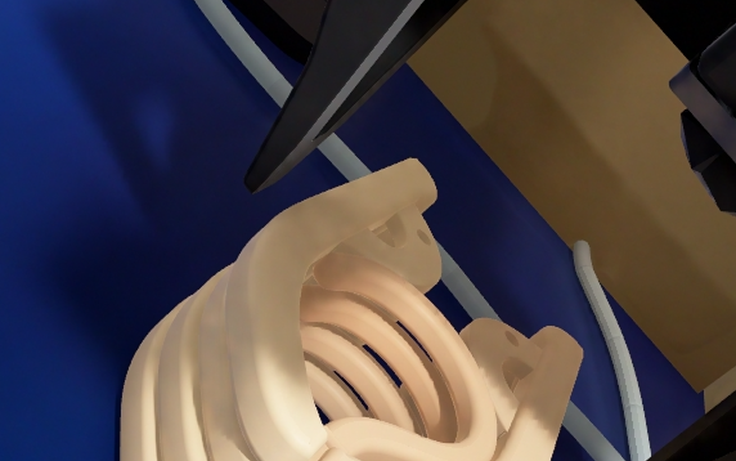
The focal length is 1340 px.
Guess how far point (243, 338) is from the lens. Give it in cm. Around 21.6 cm.
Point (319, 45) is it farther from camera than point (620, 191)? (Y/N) N.
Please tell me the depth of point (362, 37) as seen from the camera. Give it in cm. Around 22.2 cm.
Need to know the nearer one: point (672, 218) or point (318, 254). Point (318, 254).
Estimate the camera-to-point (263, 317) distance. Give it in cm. Around 21.8 cm.
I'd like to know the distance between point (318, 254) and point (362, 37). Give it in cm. Around 4.6 cm.
